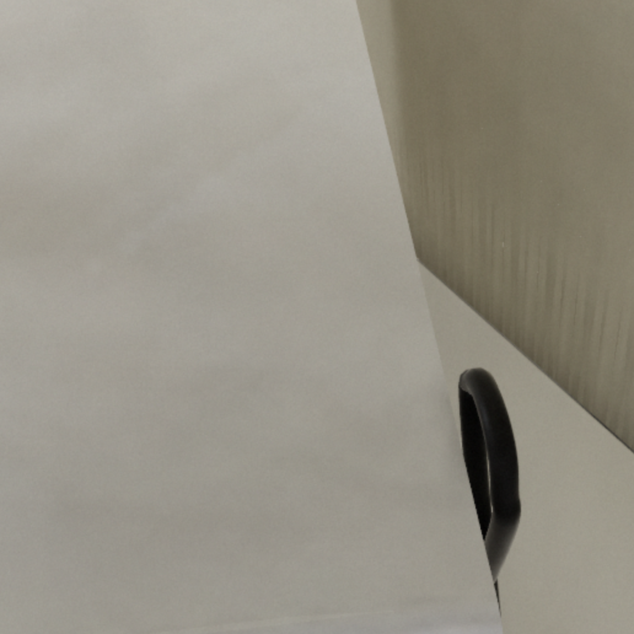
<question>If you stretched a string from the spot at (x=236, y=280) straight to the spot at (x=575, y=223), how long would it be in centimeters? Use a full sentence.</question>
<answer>The real-world distance between the spot at (x=236, y=280) and the spot at (x=575, y=223) is approximately 32.7 cm.</answer>
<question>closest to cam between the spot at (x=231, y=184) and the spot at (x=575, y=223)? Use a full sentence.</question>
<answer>Looking at the spot at (x=231, y=184) and the spot at (x=575, y=223), what sits nearer the lens is the spot at (x=231, y=184).</answer>
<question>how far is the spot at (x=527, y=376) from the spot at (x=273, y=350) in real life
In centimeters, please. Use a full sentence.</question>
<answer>Between the spot at (x=273, y=350) and the spot at (x=527, y=376), the distance is 42.5 cm.</answer>
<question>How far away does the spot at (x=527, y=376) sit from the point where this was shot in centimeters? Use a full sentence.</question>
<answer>The estimated depth of the spot at (x=527, y=376) from the camera is 65.7 cm.</answer>
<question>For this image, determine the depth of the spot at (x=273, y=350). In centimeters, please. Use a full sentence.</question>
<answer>The camera sees the spot at (x=273, y=350) at a depth of 26.1 cm.</answer>
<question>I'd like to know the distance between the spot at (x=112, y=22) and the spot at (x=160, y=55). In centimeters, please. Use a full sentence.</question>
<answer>The Euclidean distance from the spot at (x=112, y=22) to the spot at (x=160, y=55) measures 4.5 cm.</answer>
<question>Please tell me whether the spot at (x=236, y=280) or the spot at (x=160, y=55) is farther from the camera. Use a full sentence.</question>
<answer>Depth comparison of the spot at (x=236, y=280) and the spot at (x=160, y=55): the farther is the spot at (x=160, y=55).</answer>
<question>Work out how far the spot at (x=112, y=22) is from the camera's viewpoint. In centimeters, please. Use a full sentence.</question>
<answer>The spot at (x=112, y=22) lies at roughly 42.1 cm from the camera.</answer>
